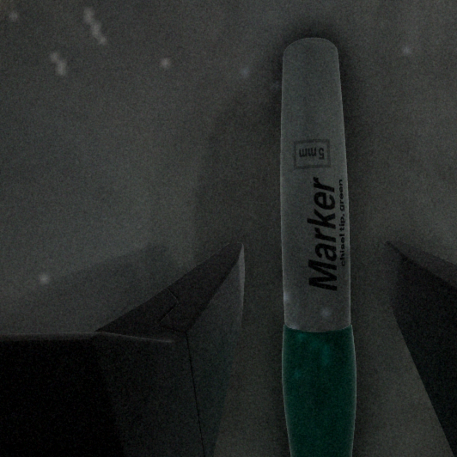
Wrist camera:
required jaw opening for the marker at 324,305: 2.0 centimeters.
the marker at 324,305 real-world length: 8.3 centimeters.
